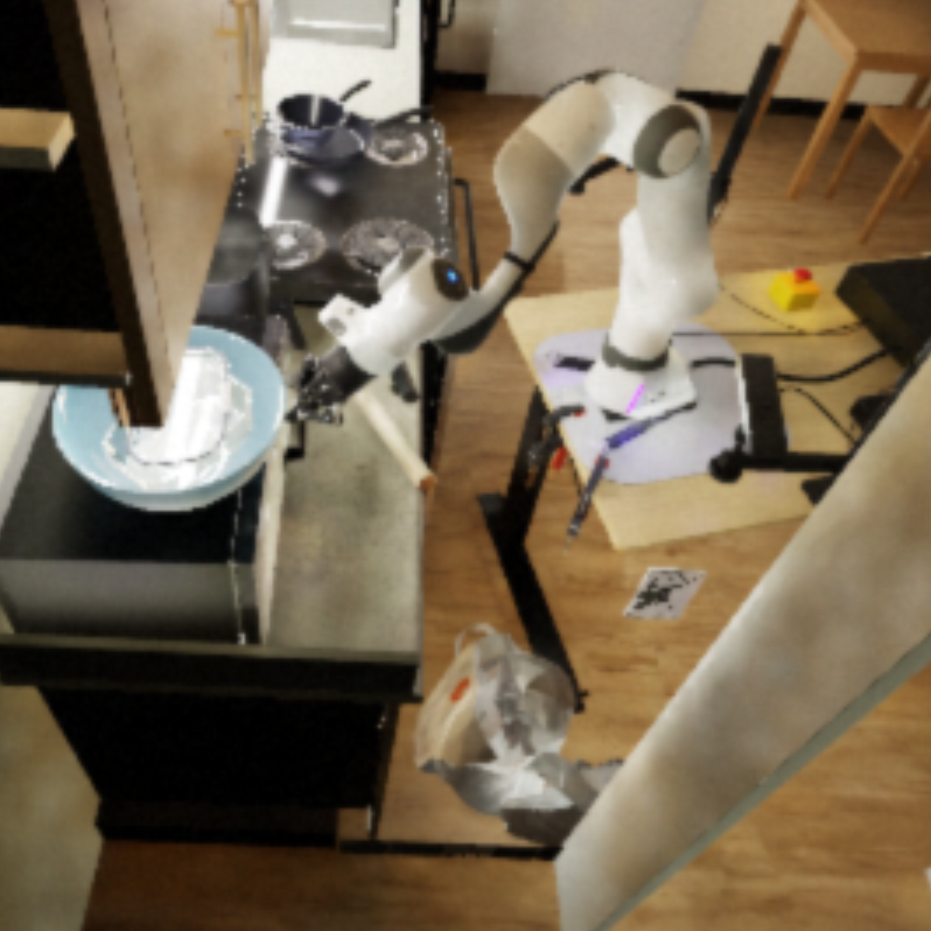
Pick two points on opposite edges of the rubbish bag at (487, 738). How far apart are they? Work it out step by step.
Actual span ≈ 33.6 cm
Opposite edges: (458, 794), (531, 654)
Span in the image = √((531 - 458)² + (794 - 654)²) = 158 px
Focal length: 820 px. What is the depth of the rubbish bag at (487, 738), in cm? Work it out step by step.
Depth = focal length · actual span / span in the image = 820 · 33.6 / 158 = 174.4 cm
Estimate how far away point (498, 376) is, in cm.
295.0
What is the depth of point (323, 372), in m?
1.221
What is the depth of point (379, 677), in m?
1.196
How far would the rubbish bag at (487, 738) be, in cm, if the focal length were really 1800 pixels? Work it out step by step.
Depth = focal length · actual span / span in the image = 1800 · 33.6 / 158 = 382.8 cm
